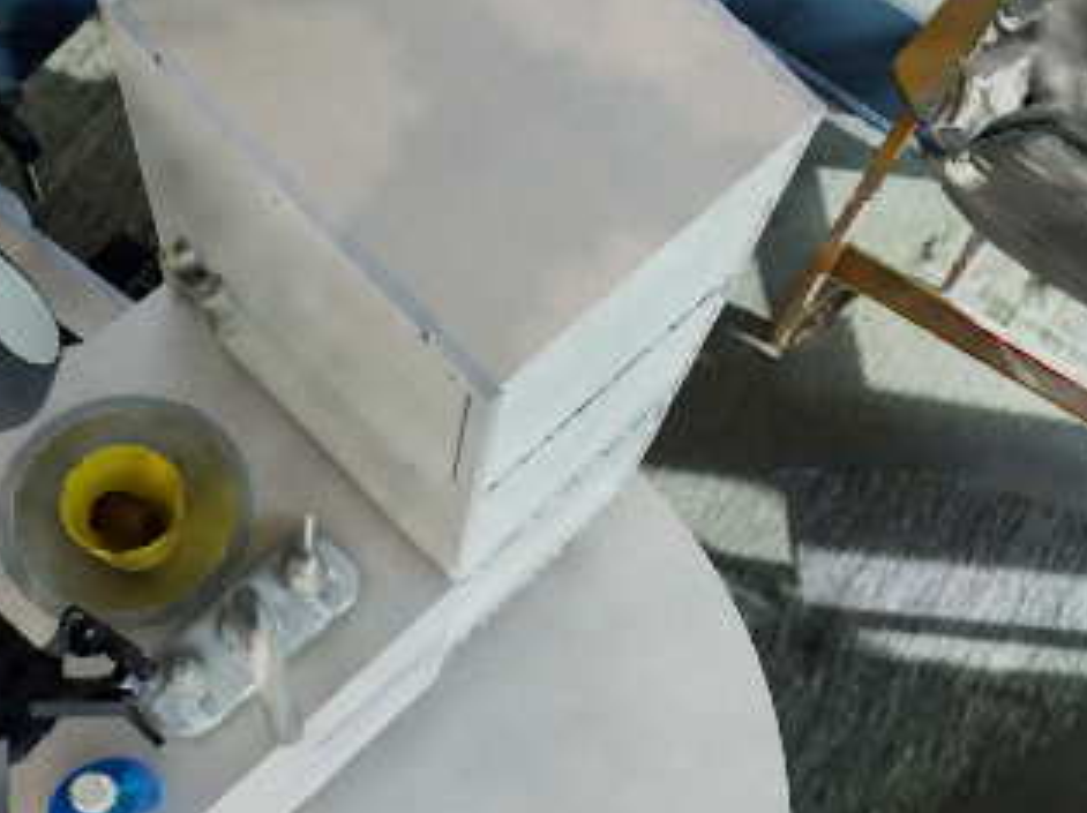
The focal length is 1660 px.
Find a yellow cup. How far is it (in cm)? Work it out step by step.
Location: (74, 506)
Opposite edges: (59, 508), (183, 508)
Apparent size = 183 − 59 = 124 px
Real size ≈ 8.7 cm
Distance = focal length × real size ÷ apparent size = 1660 × 8.7 ÷ 124 = 116.5 cm
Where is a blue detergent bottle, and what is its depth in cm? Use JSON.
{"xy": [129, 804], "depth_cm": 98.0}
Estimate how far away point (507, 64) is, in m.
0.880
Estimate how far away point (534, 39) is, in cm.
88.9
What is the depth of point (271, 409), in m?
1.172
